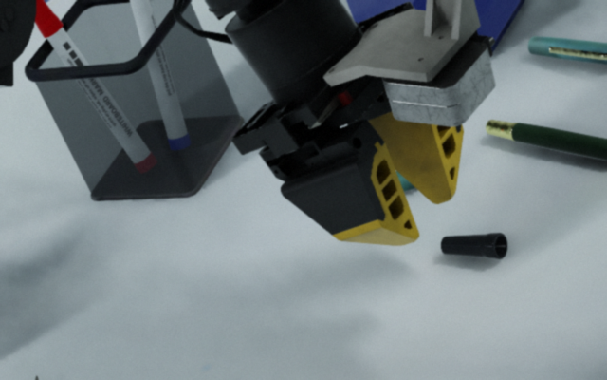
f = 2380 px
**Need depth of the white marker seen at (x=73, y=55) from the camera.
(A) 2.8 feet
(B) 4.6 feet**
(B)

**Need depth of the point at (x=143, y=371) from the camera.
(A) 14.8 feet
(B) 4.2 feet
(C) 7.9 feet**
(B)

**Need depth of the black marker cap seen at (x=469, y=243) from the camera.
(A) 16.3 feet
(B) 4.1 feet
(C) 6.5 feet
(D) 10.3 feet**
(B)

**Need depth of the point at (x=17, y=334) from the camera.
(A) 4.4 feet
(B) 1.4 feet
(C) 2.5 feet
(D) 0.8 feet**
(A)

